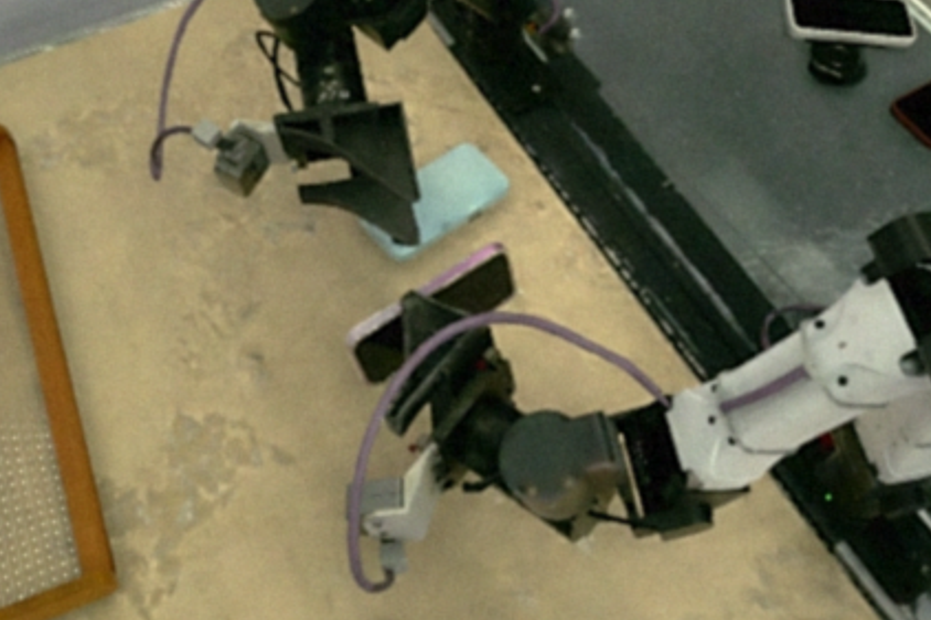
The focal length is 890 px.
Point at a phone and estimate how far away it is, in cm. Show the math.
Location: (852, 7)
Endpoints: (785, 11), (913, 22)
Span in pixels = √((913 − 785)² + (22 − 11)²) = 128 px
Real span ≈ 15.5 cm
Distance from the camera = focal length × real span / span in pixels = 890 × 15.5 / 128 = 107.8 cm
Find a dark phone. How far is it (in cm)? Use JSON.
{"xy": [918, 115], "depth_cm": 101.2}
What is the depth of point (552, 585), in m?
0.743
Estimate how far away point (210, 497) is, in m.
0.760
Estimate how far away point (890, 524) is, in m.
0.727
